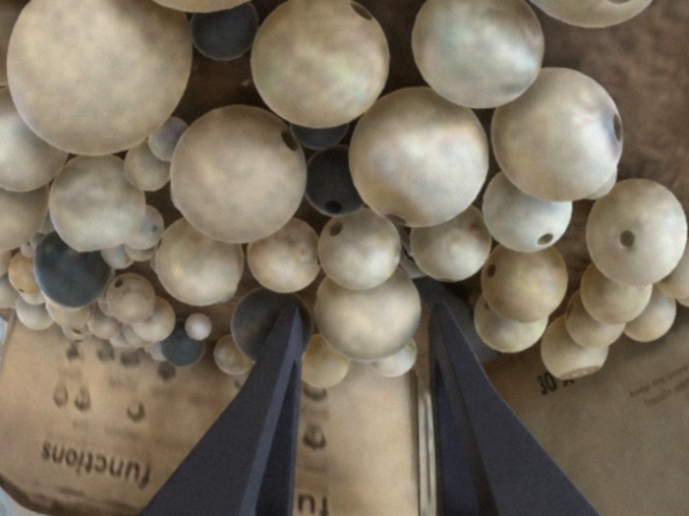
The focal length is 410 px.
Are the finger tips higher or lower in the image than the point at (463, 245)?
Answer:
Lower.
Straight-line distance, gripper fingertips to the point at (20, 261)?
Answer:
Approximately 0.142 m.
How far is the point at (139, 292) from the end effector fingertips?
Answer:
Approximately 0.084 m.
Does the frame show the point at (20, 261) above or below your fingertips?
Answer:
Above.
